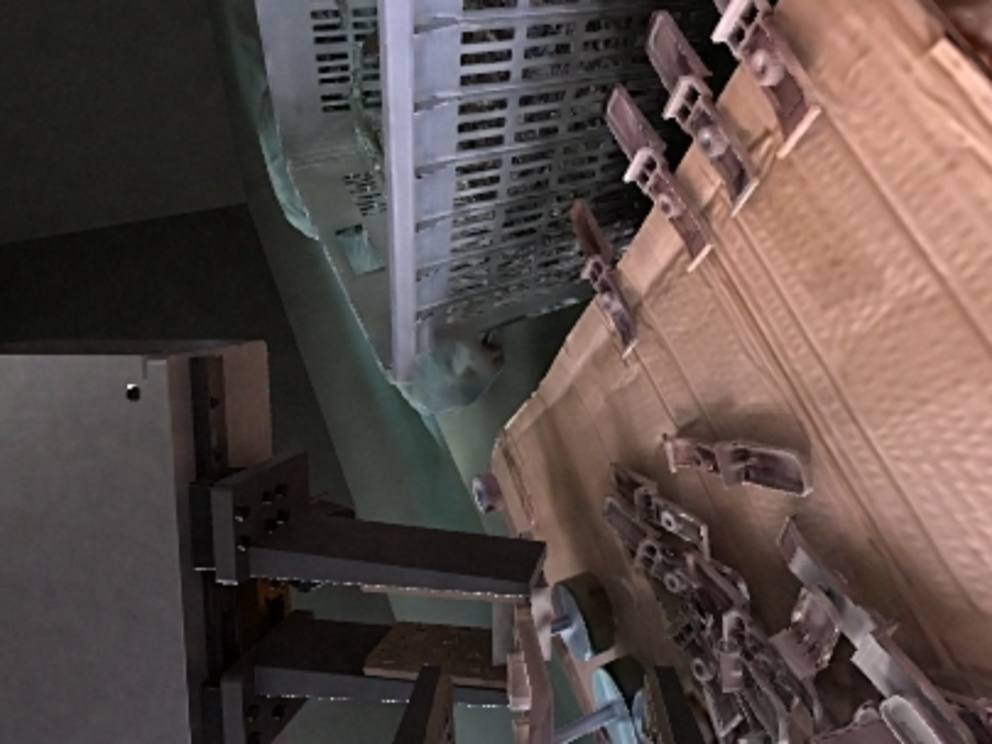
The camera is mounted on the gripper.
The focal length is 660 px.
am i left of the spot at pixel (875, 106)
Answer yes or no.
Yes.
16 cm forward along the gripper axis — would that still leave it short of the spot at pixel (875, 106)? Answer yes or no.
No.
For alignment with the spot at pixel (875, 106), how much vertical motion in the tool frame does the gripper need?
Up: 13.9 cm.
